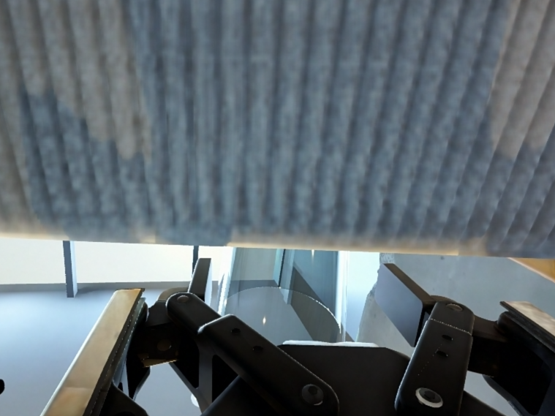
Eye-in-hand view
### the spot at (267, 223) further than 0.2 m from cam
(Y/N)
N

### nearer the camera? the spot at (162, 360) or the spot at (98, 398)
the spot at (98, 398)

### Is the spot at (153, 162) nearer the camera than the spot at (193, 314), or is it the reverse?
the spot at (153, 162)

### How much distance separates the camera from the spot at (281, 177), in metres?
0.076 m

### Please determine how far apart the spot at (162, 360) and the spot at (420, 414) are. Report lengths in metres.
0.078 m

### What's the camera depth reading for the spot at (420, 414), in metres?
0.067 m

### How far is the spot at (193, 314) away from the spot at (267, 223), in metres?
0.042 m

